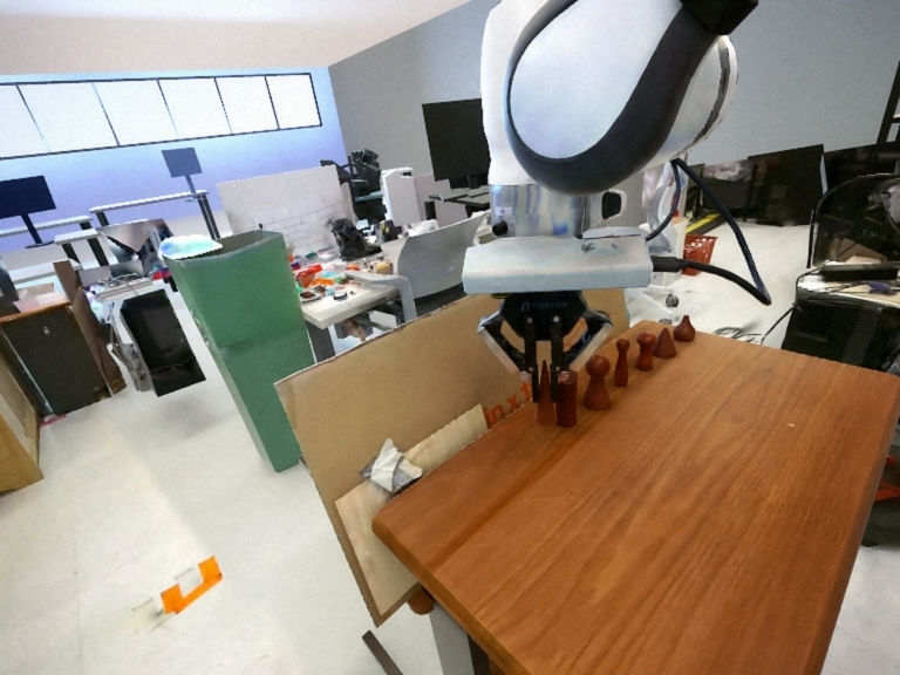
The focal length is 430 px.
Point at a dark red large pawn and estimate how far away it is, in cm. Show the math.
Pixel: (598, 369)
Opposite edges: (596, 353), (596, 411)
Apparent span = 411 - 353 = 58 px
Actual span ~ 7.7 cm
Depth = focal length * actual span / apparent span = 430 * 7.7 / 58 = 57.1 cm
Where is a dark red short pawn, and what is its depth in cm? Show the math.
Pixel: (645, 336)
Opposite edges: (645, 371), (647, 331)
Apparent span = sqrt((647 - 645)**2 + (371 - 331)**2) = 40 px
Actual span ~ 6.0 cm
Depth = focal length * actual span / apparent span = 430 * 6.0 / 40 = 64.5 cm
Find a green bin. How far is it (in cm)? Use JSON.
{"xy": [250, 348], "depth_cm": 138.3}
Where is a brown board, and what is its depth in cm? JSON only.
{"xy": [359, 414], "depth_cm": 45.6}
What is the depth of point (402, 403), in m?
0.490
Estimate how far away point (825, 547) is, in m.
0.358
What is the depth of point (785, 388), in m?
0.552
